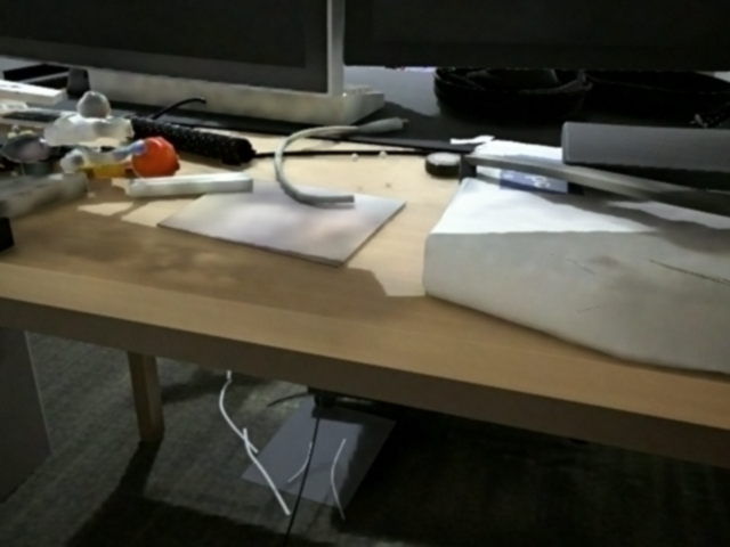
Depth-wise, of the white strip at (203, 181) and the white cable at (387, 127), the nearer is the white strip.
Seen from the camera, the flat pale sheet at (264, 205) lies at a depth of 52.8 cm.
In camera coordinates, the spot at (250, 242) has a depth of 46.5 cm.
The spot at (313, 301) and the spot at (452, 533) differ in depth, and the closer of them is the spot at (313, 301).
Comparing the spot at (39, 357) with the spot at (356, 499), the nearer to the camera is the spot at (356, 499).
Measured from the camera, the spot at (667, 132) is 55.0 cm away.
